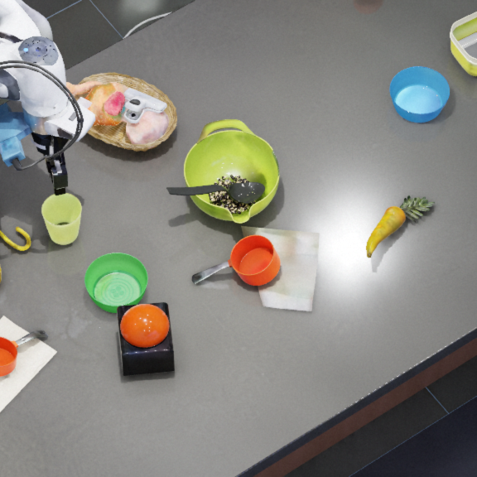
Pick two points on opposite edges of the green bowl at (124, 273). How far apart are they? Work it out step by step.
Real span ≈ 11.7 cm
Edges: (88, 292), (145, 269)
Span in pixels = √((145 − 88)² + (292 − 269)²) = 61 px
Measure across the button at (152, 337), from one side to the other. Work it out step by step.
Real span ≈ 9.7 cm
Edges: (119, 341), (172, 336)
Span in pixels = √((172 − 119)² + (341 − 336)²) = 53 px
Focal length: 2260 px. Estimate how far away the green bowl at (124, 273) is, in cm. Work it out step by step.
Distance from the camera = focal length × real span / span in pixels = 2260 × 11.7 / 61 = 433.5 cm
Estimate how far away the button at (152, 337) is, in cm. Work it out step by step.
Distance from the camera = focal length × real span / span in pixels = 2260 × 9.7 / 53 = 413.6 cm
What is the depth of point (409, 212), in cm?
435.0
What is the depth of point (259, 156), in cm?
440.3
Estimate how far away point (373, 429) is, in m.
5.148
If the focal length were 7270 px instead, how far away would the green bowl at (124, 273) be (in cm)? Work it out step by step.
Distance from the camera = focal length × real span / span in pixels = 7270 × 11.7 / 61 = 1394.4 cm
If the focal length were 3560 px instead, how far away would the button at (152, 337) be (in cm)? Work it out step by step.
Distance from the camera = focal length × real span / span in pixels = 3560 × 9.7 / 53 = 651.5 cm
